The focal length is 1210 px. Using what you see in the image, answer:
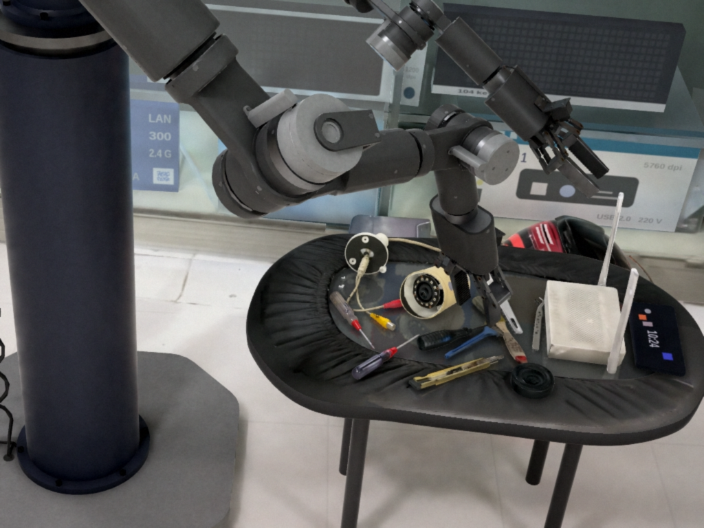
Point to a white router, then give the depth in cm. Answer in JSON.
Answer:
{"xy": [595, 320], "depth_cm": 172.1}

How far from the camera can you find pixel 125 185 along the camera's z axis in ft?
5.41

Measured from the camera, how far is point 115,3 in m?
1.03

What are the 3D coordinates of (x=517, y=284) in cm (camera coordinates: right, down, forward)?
(25.0, 3.1, 182.9)

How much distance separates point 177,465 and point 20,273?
455 millimetres

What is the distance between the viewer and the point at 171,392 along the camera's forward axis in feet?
6.89

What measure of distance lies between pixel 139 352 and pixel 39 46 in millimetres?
838

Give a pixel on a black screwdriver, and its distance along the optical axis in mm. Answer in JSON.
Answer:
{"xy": [447, 335], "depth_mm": 1686}

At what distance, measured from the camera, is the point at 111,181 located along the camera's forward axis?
1.61 m

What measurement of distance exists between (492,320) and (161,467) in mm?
651

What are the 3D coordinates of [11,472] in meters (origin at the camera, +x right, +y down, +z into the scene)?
(-0.541, 0.331, 1.920)

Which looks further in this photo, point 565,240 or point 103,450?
point 565,240

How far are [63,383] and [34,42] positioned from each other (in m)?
0.55

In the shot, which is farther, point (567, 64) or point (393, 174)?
point (567, 64)

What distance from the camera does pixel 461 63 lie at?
168.1cm

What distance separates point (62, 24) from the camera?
1.47 meters

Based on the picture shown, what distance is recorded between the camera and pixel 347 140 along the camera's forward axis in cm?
106.9

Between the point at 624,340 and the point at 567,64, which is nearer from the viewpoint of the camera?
the point at 624,340

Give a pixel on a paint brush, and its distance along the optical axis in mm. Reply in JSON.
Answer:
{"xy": [520, 359], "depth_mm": 1668}

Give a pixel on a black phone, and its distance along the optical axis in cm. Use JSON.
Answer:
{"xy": [643, 319], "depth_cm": 175.9}

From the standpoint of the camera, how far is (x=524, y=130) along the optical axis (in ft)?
5.49
